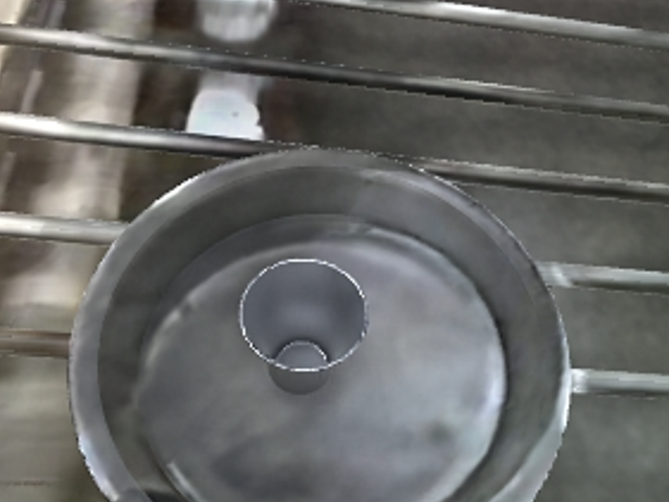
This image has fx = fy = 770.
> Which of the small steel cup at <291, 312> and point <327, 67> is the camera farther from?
Point <327, 67>.
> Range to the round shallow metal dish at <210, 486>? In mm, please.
411 mm.
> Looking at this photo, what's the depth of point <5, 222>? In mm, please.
490 mm.
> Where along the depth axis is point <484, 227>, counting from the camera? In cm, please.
47.0 cm.
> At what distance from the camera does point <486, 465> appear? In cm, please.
42.1 cm.
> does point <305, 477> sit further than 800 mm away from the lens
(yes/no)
No.
